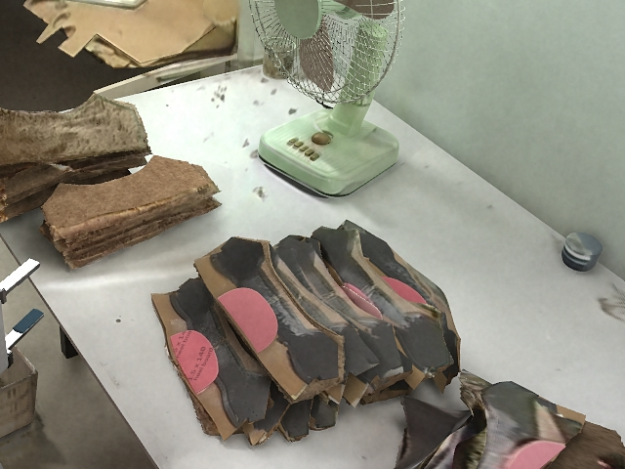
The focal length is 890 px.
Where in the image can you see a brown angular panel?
(77, 201)

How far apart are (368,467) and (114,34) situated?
1.449 meters

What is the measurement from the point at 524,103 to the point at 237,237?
71.5cm

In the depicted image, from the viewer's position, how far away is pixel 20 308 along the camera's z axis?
2549 millimetres

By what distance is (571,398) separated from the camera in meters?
1.534

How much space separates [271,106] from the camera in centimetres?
219.9

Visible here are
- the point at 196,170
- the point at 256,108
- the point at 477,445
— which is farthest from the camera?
the point at 256,108

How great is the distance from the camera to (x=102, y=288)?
161.1 centimetres

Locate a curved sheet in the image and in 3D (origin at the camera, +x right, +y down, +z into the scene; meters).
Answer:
[513,423], at (0.306, 0.288, 1.353)

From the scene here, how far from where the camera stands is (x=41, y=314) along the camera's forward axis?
1409 millimetres

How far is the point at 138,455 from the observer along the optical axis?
2.197 meters

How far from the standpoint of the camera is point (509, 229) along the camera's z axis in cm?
190.6

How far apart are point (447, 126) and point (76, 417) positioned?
1.182 meters

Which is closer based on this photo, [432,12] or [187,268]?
[187,268]

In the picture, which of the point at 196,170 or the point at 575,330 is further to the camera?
the point at 196,170

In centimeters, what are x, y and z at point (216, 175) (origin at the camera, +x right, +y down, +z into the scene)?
(-20.9, -12.9, 193.5)

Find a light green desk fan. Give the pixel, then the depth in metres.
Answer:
(337,139), 1.989 metres

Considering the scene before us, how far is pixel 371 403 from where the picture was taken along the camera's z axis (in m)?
1.465

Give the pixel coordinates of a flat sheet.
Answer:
(209, 338)

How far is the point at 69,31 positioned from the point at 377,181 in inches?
37.11

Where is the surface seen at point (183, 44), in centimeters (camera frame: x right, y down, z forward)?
(-34.1, -50.1, 234.4)
